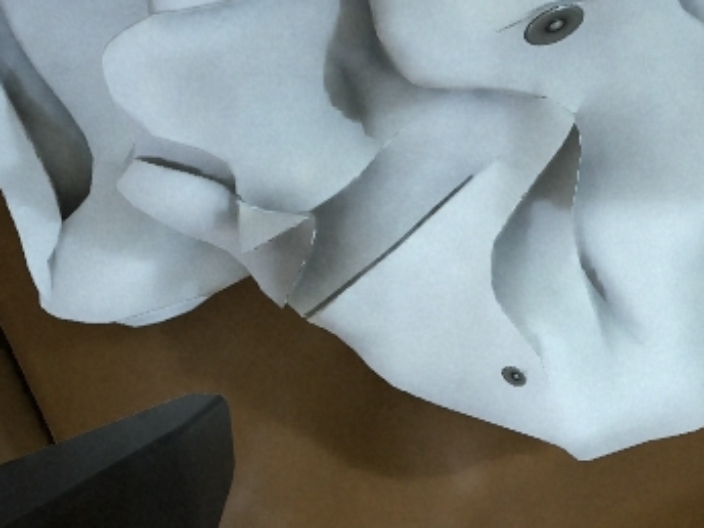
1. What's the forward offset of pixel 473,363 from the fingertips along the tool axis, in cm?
around 11.8 centimeters
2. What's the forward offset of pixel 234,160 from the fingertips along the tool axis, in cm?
around 12.4 centimeters
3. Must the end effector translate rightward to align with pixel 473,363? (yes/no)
no
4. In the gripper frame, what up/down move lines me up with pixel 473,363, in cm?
3.9 centimeters down
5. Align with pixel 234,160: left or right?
left
